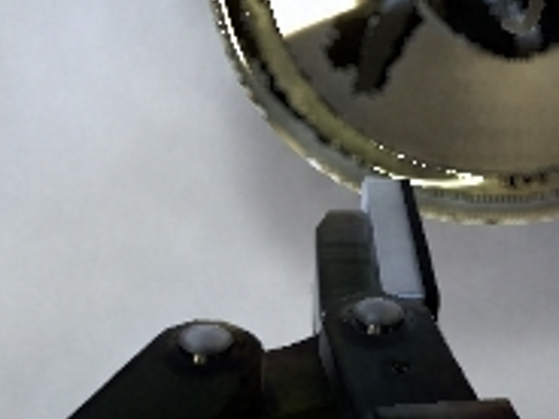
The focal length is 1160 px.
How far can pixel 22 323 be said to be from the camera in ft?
0.850

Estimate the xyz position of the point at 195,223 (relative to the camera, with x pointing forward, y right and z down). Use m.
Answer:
(0.248, -0.018, 0.003)

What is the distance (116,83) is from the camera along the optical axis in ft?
0.762

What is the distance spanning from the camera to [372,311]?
0.121 metres

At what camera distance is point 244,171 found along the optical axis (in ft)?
0.793

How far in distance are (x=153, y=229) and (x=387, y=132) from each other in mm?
72

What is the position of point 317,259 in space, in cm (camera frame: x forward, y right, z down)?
(14.7, 0.5, 0.6)

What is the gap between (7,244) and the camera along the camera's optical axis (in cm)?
24.9

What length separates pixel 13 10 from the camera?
0.225 meters

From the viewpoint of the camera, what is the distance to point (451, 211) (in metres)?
0.200

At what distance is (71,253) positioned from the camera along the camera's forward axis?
0.251m

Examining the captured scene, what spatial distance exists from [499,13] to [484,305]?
91 millimetres

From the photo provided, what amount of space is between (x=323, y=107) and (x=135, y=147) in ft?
0.195

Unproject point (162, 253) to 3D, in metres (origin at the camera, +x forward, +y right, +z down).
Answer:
(0.251, -0.025, 0.010)

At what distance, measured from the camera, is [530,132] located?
19.6 centimetres
